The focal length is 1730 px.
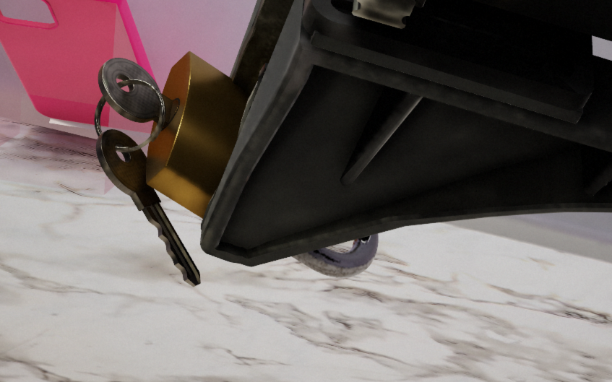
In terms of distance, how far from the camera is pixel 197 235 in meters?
0.788

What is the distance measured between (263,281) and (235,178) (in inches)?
15.92

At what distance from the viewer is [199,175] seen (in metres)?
0.352

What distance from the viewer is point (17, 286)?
27.59 inches

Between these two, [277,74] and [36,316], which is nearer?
[277,74]

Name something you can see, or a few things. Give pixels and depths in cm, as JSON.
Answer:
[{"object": "keys", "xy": [145, 103], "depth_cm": 35.8}]

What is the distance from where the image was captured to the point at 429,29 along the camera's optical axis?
292mm

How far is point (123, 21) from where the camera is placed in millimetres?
825

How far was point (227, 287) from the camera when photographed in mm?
723

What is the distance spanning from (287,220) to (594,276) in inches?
18.02

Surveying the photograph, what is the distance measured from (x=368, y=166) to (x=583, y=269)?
475 millimetres

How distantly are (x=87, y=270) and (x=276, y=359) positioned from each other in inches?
4.54

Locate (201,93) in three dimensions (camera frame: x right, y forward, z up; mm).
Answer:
(-22, 363, 20)

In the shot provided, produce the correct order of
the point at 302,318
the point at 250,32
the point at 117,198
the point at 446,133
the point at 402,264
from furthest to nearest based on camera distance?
the point at 117,198
the point at 402,264
the point at 302,318
the point at 250,32
the point at 446,133

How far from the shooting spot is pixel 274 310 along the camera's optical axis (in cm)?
70.3

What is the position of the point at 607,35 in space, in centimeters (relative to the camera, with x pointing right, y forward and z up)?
(5.1, 29.1, 2.6)

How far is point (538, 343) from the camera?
695 millimetres
